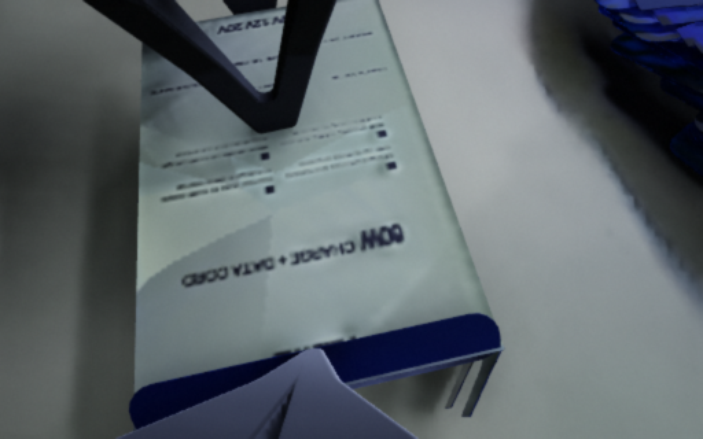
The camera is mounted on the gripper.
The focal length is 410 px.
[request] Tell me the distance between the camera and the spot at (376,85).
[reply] About 15.3cm.
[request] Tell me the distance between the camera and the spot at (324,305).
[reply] About 11.7cm.
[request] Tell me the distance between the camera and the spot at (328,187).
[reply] About 13.4cm.
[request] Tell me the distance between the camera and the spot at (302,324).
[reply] About 11.5cm.
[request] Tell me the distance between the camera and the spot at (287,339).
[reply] About 11.4cm.
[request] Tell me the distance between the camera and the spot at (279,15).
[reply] About 17.1cm.
